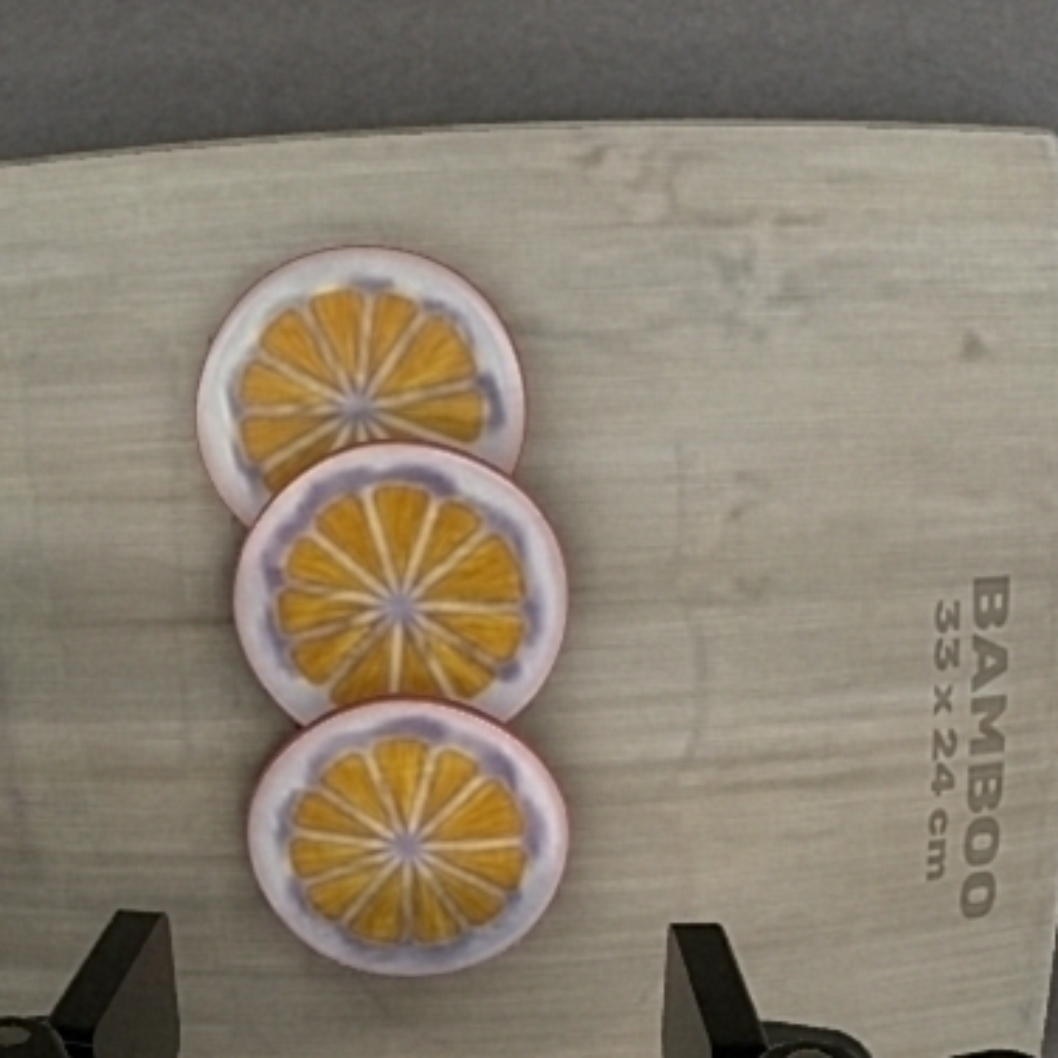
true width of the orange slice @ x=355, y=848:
5.6 centimetres.
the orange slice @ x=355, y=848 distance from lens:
19.5 centimetres.
